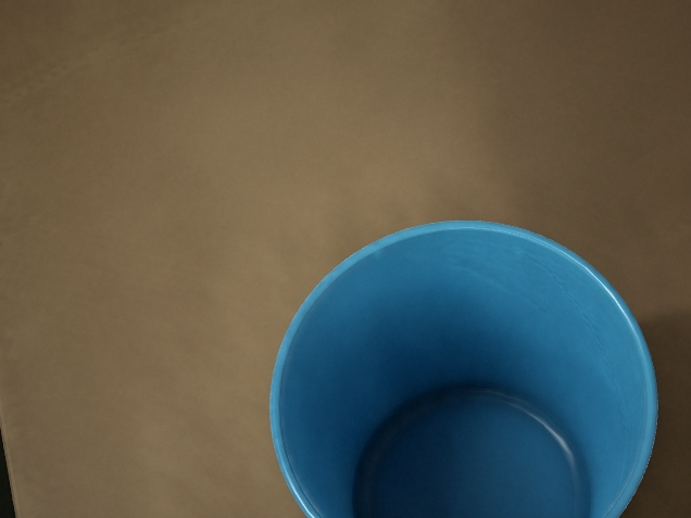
Q: How far apart are the surface at 172,420 and the surface at 454,273 in real space, point to point? I need it in cm. Leave out the unit.
A: 9.8
Q: Who's farther from the camera here, the surface at 68,280 or the surface at 612,498?
A: surface at 68,280
Q: Please verify whether the lens is less than 20 cm from the surface at 40,115.
A: no
Q: Depth of the surface at 454,273 from the viewer? I need it in cm. Leave out the unit.
A: 44.4
Q: In this picture, how far from the camera is the surface at 185,191? I need it in cm. Leave out the unit.
A: 52.7
Q: the camera and the surface at 172,420 more than 100 cm apart?
A: no
